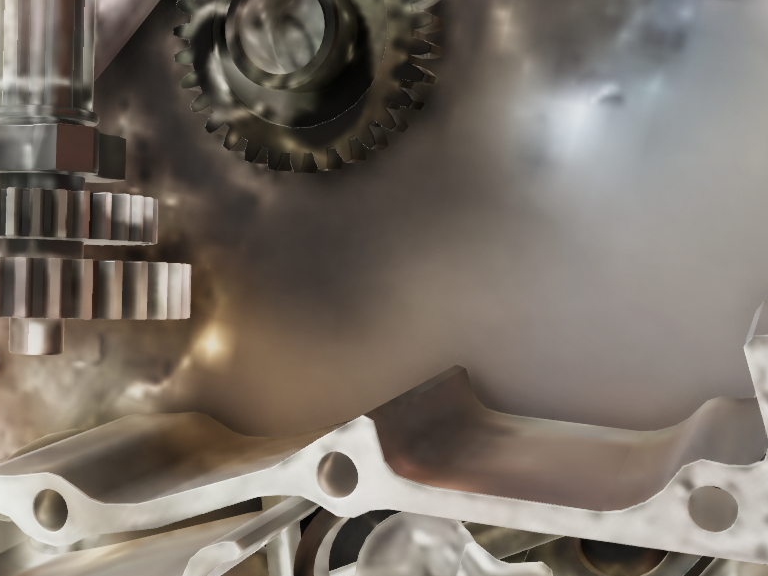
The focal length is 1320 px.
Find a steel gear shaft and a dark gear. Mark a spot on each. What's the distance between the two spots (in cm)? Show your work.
Steel gear shaft: pixel (34, 124), depth ≈ 25.3 cm
Dark gear: pixel (236, 8), depth ≈ 25.8 cm
Difference across the image ≈ 4.5 cm
Depth difference = 25.8 − 25.3 = 0.5 cm
Total distance = √(difference across the image² + depth difference²) = √(4.5² + 0.5²) = 4.5 cm
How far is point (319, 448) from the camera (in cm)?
21.2
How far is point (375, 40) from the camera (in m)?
0.262
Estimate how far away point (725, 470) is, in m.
0.189
